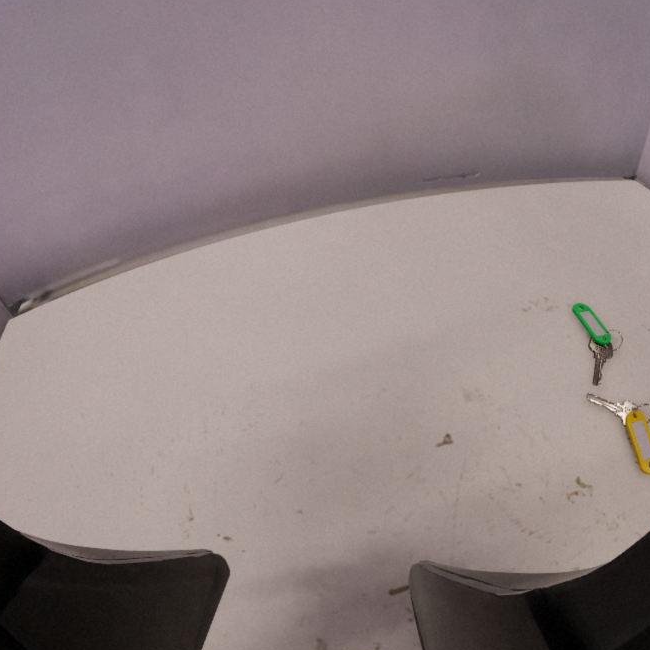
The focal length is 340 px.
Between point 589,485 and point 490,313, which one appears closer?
point 589,485

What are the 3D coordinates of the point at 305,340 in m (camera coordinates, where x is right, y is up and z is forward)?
(-0.015, -0.012, 0.259)

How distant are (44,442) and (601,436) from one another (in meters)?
0.428

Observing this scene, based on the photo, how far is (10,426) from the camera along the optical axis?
0.733 feet

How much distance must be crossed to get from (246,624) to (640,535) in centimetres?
24.0

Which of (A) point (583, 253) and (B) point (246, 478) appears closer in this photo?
(B) point (246, 478)

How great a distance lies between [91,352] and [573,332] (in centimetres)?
43.0

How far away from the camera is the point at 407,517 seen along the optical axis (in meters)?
0.165

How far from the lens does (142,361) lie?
0.262 meters

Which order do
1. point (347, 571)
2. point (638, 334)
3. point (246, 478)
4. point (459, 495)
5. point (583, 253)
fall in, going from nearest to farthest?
point (347, 571) < point (459, 495) < point (246, 478) < point (638, 334) < point (583, 253)

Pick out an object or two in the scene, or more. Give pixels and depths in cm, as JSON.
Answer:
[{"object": "key", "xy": [607, 353], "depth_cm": 21.1}]

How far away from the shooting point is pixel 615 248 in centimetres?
30.3

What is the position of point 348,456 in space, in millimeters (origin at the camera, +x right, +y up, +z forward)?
(14, -78, 194)

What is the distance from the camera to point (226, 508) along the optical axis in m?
0.178

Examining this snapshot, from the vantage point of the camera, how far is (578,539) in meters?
0.133

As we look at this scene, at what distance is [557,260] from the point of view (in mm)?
295

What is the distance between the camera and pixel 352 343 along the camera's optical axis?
0.252 m

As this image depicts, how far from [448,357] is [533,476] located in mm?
103
